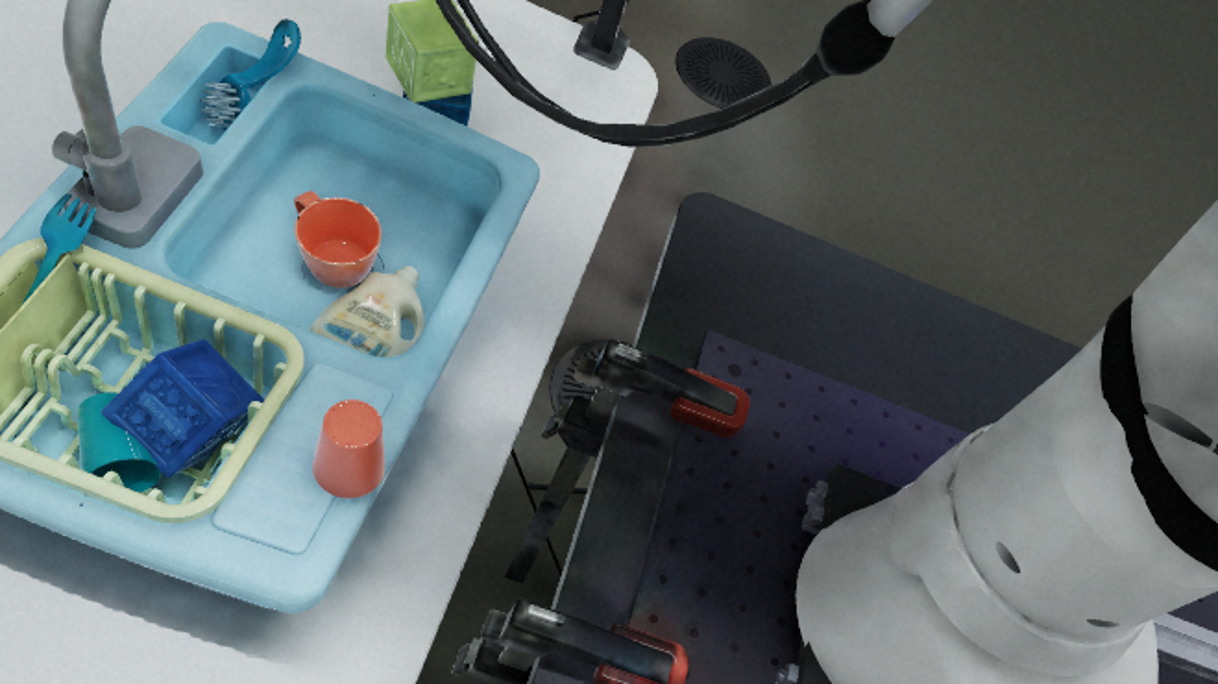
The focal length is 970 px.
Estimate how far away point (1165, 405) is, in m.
0.372
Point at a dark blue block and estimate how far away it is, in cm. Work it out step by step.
Position in the image: (163, 409)
Endpoints: (144, 445), (227, 362)
Size in pixels = √((227 - 144)² + (445 - 362)²) = 117 px
Physical size ≈ 7.0 cm
Depth = focal length × physical size / size in pixels = 970 × 7.0 / 117 = 58.0 cm
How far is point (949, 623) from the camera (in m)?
0.465
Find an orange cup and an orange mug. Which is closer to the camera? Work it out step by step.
Orange cup: at (348, 435), depth ≈ 52.2 cm
Orange mug: at (324, 228), depth ≈ 70.5 cm
Comparison: 52.2 < 70.5
Answer: orange cup
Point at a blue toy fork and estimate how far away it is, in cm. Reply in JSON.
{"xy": [67, 237], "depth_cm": 57.5}
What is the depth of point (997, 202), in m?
2.101
